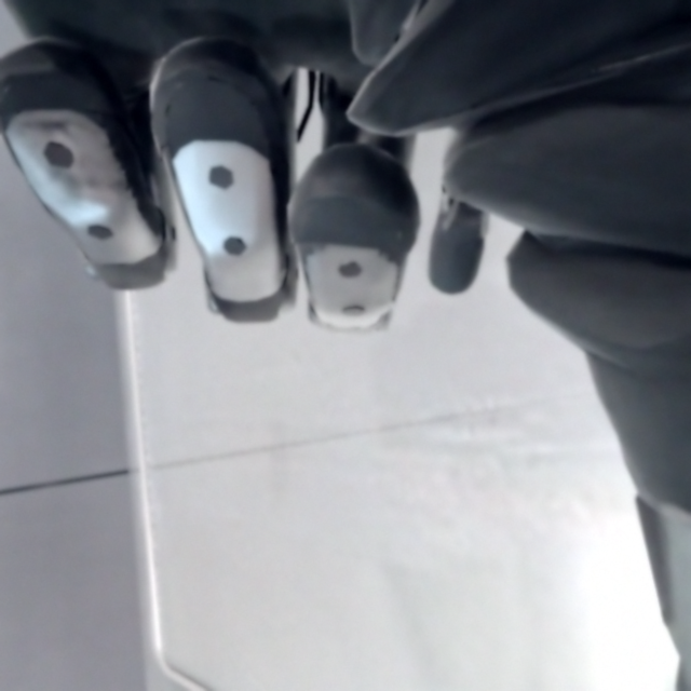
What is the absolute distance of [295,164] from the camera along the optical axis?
90 millimetres

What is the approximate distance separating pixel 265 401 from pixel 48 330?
468mm

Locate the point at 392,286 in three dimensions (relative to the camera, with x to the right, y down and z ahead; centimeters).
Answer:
(0.5, -0.7, 6.8)

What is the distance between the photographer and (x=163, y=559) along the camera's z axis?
416 mm

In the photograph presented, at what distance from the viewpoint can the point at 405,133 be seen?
34 mm

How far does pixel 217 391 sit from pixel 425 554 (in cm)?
16.7

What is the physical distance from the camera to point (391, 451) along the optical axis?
9.64 inches

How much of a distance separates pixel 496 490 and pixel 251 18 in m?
0.177

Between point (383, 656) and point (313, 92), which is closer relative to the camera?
point (313, 92)

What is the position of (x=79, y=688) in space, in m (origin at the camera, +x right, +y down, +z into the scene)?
(-0.303, 0.391, 0.701)

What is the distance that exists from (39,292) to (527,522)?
2.066 feet

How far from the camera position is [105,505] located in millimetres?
721

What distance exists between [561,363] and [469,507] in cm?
6.3

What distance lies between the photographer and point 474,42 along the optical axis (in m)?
0.026

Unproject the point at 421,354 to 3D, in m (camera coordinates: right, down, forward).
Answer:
(0.029, 0.003, 0.231)

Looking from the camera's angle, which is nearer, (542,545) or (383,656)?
(542,545)

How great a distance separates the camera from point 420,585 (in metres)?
0.235

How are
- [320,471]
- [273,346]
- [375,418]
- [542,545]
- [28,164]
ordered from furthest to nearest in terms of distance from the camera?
[273,346]
[320,471]
[375,418]
[542,545]
[28,164]

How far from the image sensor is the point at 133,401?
441mm

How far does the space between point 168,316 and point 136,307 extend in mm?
54

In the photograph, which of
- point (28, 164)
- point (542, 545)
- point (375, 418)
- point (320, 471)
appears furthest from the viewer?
point (320, 471)

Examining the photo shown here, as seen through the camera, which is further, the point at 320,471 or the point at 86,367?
the point at 86,367

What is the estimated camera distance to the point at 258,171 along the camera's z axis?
60mm
